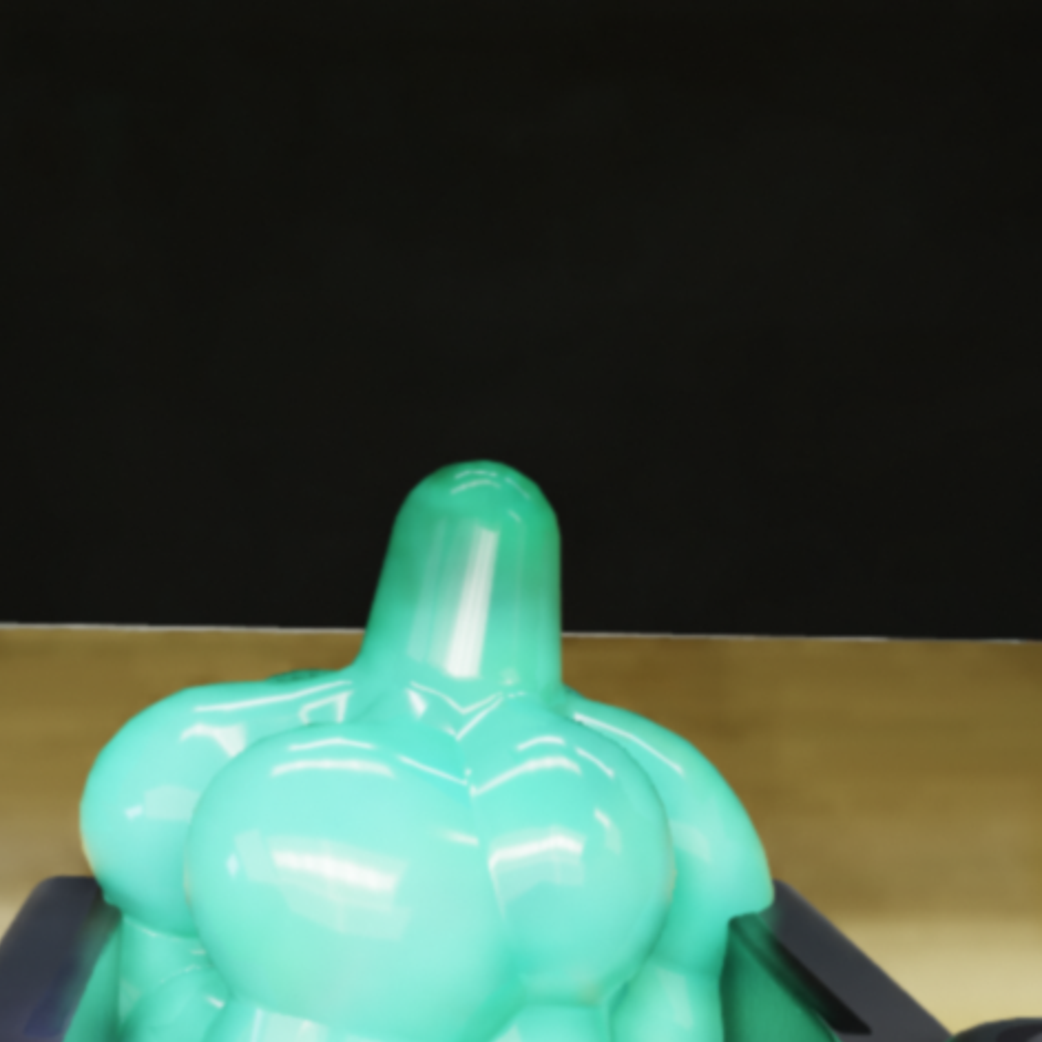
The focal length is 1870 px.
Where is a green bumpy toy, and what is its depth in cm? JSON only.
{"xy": [330, 888], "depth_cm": 9.4}
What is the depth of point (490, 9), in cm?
16.8
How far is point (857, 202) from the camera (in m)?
0.179
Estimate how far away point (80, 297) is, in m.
0.190
